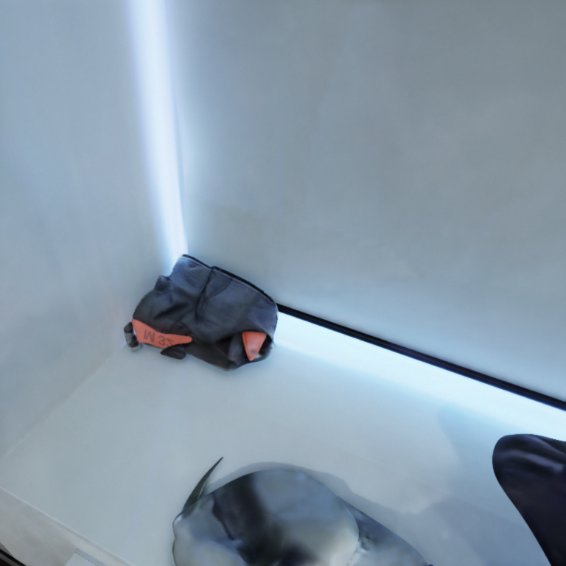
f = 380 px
Estimate depth: the surface at column 223, row 250. Measure in inches. Number only.
28.0
Taking depth into account, what's the distance between the surface at column 223, row 250 and the dark grey crumpled fabric at column 231, row 339? Measure in inches. Number only.
6.5
the depth at the surface at column 315, row 483? Measure in inches. Number only.
19.1
